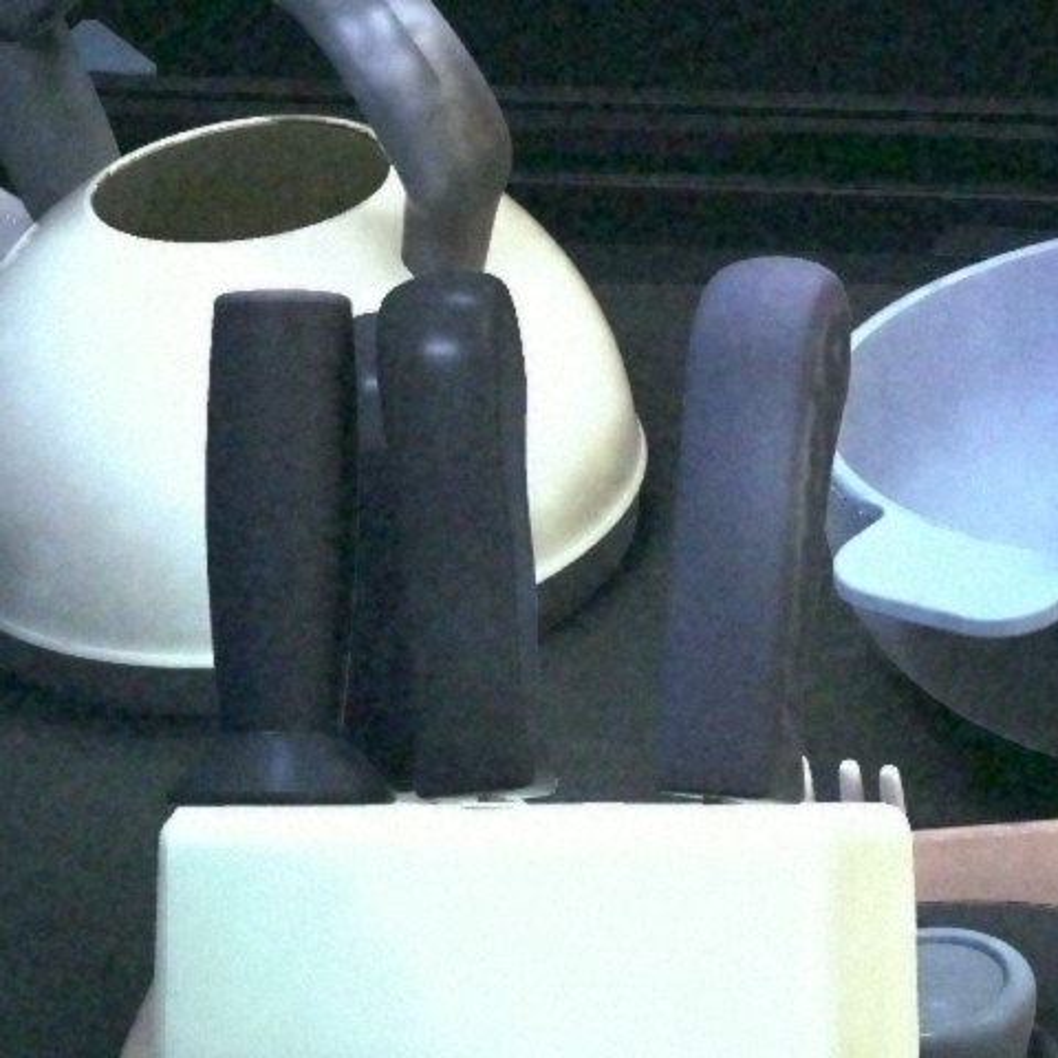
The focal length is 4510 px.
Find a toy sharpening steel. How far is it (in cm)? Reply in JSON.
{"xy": [274, 510], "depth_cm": 46.7}
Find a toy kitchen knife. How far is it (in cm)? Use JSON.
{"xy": [455, 563], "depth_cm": 46.3}
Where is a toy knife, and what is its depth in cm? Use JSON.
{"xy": [719, 602], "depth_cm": 45.4}
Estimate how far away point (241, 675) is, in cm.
46.8
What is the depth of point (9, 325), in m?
0.758
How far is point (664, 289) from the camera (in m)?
0.885
